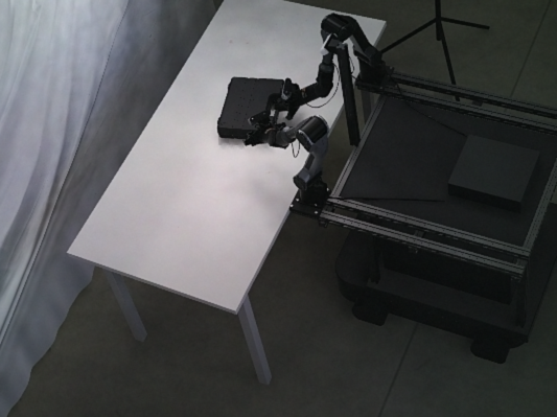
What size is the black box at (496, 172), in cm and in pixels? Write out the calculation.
Actual size ≈ 26.6 cm
Edge pixels: (456, 162), (531, 182)
Size in pixels = √((531 - 456)² + (182 - 162)²) = 78 px
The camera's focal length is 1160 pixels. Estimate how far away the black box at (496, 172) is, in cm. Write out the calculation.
Depth = focal length · actual size / size in pixels = 1160 · 26.6 / 78 = 395.6 cm
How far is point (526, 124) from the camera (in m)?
4.184
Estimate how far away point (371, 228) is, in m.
4.048
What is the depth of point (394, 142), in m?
4.266
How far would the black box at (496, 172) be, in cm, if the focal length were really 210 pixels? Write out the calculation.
Depth = focal length · actual size / size in pixels = 210 · 26.6 / 78 = 71.6 cm
